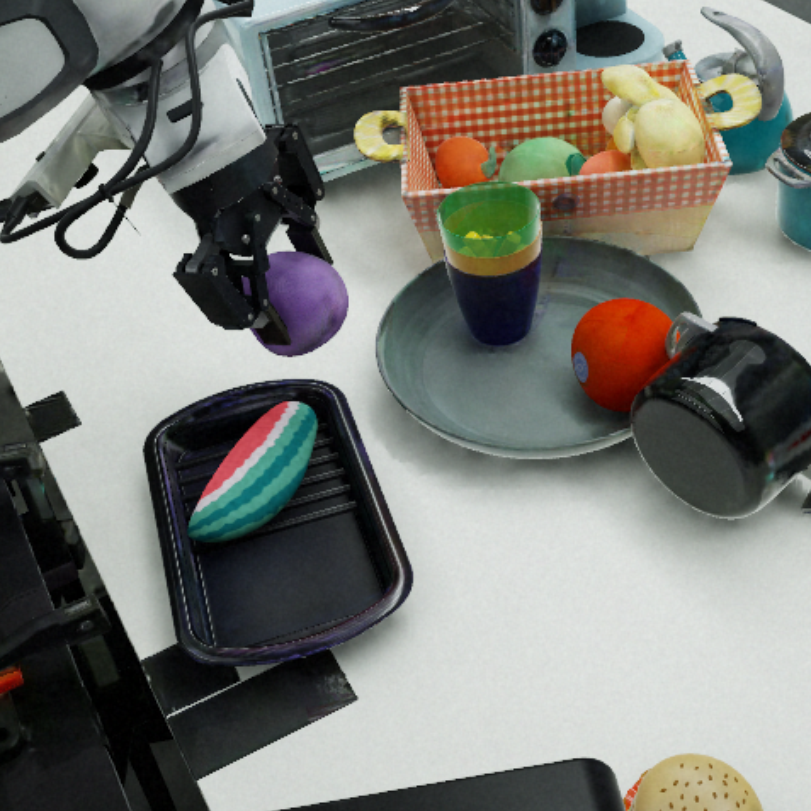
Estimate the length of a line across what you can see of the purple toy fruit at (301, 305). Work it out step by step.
Real size ≈ 7.2 cm
Edges: (289, 357), (314, 256)
Size in the image = √((314 - 289)² + (357 - 256)²) = 104 px
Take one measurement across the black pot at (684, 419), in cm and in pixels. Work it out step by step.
Real size ≈ 10.5 cm
Edges: (764, 506), (787, 343)
Size in the image = √((787 - 764)² + (506 - 343)²) = 165 px
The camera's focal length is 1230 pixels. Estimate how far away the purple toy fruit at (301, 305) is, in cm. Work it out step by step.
Distance from the camera = focal length × real size / size in the image = 1230 × 7.2 / 104 = 85.2 cm
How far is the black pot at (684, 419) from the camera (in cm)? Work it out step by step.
Distance from the camera = focal length × real size / size in the image = 1230 × 10.5 / 165 = 78.3 cm
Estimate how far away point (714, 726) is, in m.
0.72
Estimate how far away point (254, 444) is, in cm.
86.9
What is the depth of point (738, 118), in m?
1.02
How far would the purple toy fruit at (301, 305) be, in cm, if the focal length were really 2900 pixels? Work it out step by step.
Distance from the camera = focal length × real size / size in the image = 2900 × 7.2 / 104 = 200.8 cm
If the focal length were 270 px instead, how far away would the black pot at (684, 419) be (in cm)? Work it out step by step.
Distance from the camera = focal length × real size / size in the image = 270 × 10.5 / 165 = 17.2 cm
